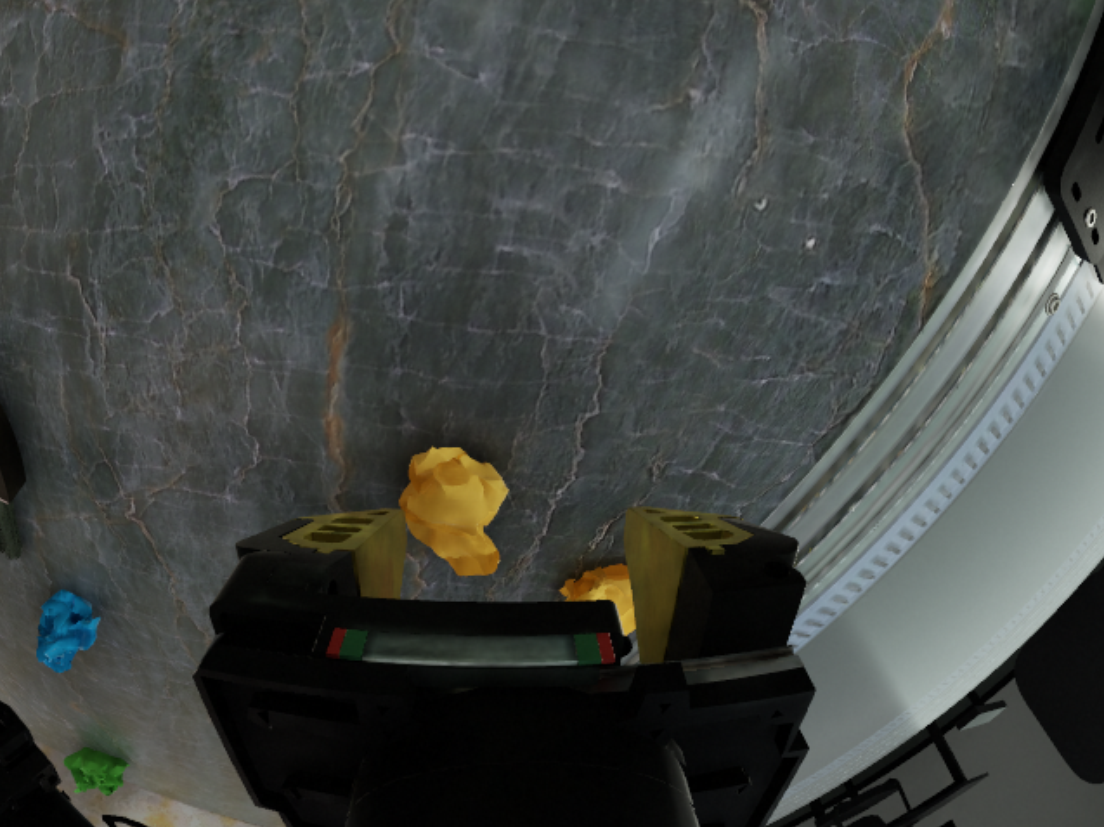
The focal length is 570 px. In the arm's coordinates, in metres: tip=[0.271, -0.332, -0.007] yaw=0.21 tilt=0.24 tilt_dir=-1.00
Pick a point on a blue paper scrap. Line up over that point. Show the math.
Blue paper scrap: at (59, 625)
Spot straight below the gripper: (505, 466)
Error right in the picture ~ -0.227 m
Error up in the picture ~ -0.093 m
Picture right, in the arm's axes = (cos(yaw), sin(yaw)) = (cos(0.21), sin(0.21)) = (0.978, 0.208)
Picture up, in the arm's axes = (-sin(yaw), cos(yaw)) = (-0.208, 0.978)
Move = error right * picture right + error up * picture up = -0.227 * (0.978, 0.208) + (-0.093) * (-0.208, 0.978) = (-0.203, -0.138) m
Goal = tip + move = (0.271, -0.332) + (-0.203, -0.138) = (0.068, -0.470) m
Distance to move = sqrt((-0.203)**2 + (-0.138)**2) = 0.245 m
Lined up before the move (within 0.02 m)? 0.245 >= 0.02, so no
